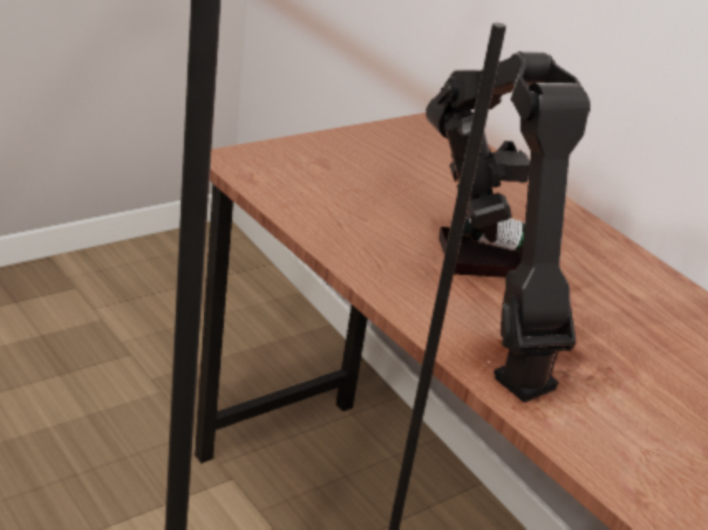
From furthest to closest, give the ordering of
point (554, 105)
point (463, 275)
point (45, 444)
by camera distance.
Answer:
point (45, 444), point (463, 275), point (554, 105)

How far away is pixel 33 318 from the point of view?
2611 mm

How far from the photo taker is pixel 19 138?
2.648 metres

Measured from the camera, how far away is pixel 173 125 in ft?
9.550

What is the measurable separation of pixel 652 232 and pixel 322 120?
3.604ft

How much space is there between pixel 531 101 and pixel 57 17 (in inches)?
65.45

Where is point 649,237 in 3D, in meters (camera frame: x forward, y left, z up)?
(1.769, -0.512, 0.047)

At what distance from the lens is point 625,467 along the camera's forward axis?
126.9cm

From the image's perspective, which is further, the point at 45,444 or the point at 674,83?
the point at 45,444

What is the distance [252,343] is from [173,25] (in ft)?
2.902

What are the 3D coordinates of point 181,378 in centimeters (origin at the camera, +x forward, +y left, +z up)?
(123.8, 20.9, -13.7)

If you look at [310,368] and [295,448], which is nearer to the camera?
[295,448]

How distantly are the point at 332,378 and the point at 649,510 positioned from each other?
4.066ft

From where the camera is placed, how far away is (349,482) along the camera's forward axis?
2.249 meters

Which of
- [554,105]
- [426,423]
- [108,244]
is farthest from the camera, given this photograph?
[108,244]

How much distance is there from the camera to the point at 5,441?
2.221 meters

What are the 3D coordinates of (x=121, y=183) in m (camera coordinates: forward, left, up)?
(2.904, 0.658, 0.233)

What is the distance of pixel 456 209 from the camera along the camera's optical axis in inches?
47.63

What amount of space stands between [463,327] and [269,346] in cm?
121.4

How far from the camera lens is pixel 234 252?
3.017 m

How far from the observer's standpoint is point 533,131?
1265mm

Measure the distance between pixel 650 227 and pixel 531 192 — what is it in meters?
0.538

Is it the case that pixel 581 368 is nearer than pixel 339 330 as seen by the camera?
Yes
